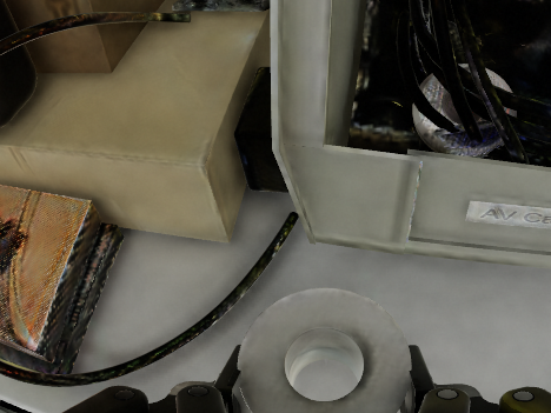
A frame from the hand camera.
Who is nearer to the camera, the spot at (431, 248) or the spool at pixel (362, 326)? the spool at pixel (362, 326)
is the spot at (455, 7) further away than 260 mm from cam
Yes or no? no
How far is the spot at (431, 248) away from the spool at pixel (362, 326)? 66 mm
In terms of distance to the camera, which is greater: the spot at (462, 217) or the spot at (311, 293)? the spot at (462, 217)
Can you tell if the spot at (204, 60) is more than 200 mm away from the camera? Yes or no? yes
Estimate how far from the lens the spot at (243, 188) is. 266 mm
